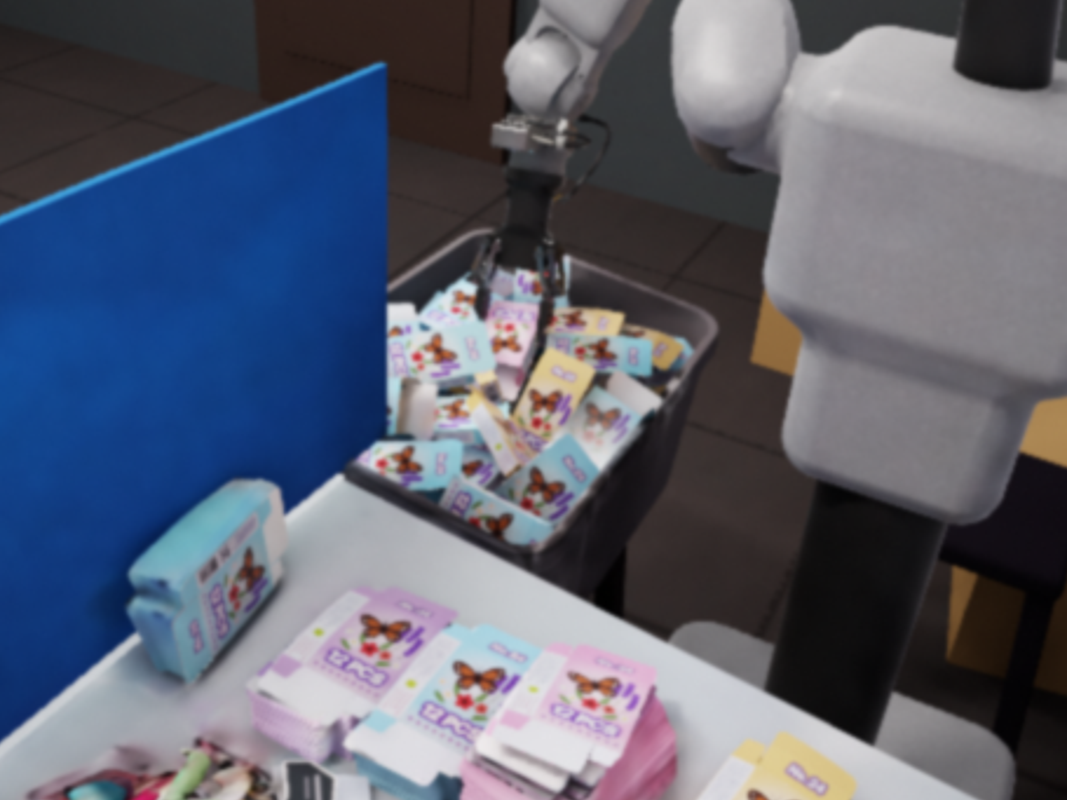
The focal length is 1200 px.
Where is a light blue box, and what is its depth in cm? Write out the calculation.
Pixel: (216, 594)
Opposite edges: (145, 645), (277, 488)
Span in the image = √((277 - 145)² + (645 - 488)²) = 205 px
Physical span ≈ 15.7 cm
Distance = focal length × physical span / span in the image = 1200 × 15.7 / 205 = 91.9 cm
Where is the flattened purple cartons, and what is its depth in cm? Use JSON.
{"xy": [338, 669], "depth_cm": 88.0}
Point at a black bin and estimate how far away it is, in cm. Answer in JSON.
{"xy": [587, 561], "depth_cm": 127.1}
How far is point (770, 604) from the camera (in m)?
2.119
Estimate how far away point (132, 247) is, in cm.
81.5
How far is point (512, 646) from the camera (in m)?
0.919
